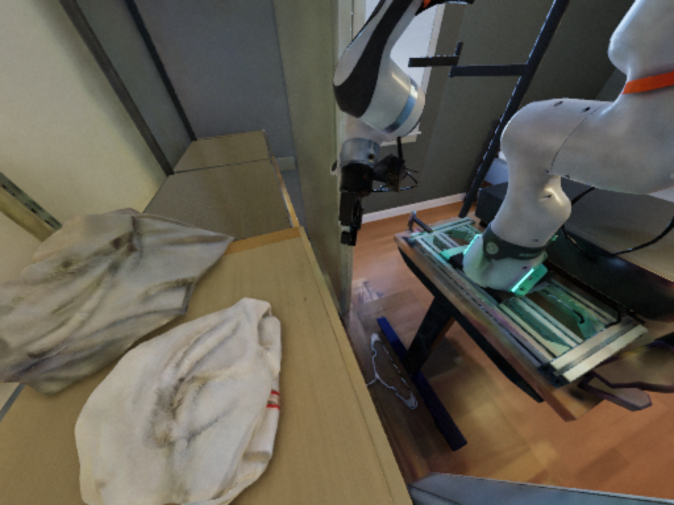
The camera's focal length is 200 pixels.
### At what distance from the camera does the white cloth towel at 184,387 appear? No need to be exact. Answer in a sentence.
The white cloth towel at 184,387 is at a depth of 8 inches.

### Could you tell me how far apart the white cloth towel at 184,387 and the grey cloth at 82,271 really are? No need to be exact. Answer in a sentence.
The direct distance between the white cloth towel at 184,387 and the grey cloth at 82,271 works out to 11 inches.

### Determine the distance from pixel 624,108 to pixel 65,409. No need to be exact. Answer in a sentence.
The distance from pixel 624,108 to pixel 65,409 is 33 inches.

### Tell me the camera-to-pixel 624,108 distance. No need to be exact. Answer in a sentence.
Looking through the camera, pixel 624,108 is about 11 inches away.

